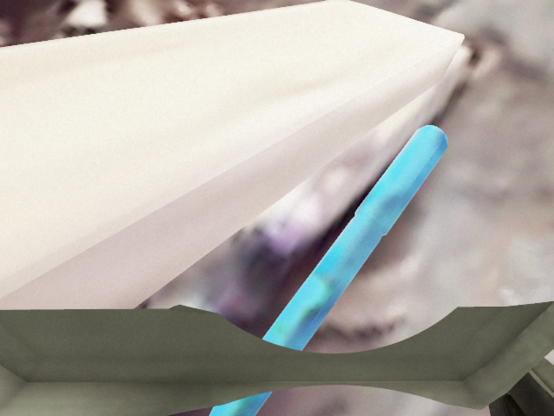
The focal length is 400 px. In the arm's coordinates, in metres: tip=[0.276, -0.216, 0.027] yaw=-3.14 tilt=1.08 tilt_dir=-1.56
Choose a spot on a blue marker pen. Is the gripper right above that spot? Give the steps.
Blue marker pen: at (329, 283)
Spot straight below the gripper: (315, 360)
Offset right in the picture ≈ 0.005 m
Offset up in the picture ≈ 0.018 m
Picture right, in the arm's axes = (cos(yaw), sin(yaw)) = (cos(-3.14), sin(-3.14)) = (-1.000, -0.002)
Picture up, in the arm's axes = (-sin(yaw), cos(yaw)) = (0.002, -1.000)
Move = offset right × picture right + offset up × picture up = 0.005 × (-1.000, -0.002) + 0.018 × (0.002, -1.000) = (-0.005, -0.018) m
Goal = tip + move = (0.276, -0.216) + (-0.005, -0.018) = (0.271, -0.234) m
Distance to move = √((-0.005)² + (-0.018)²) = 0.019 m
Lined up (within 0.02 m)? 0.019 < 0.02, so yes
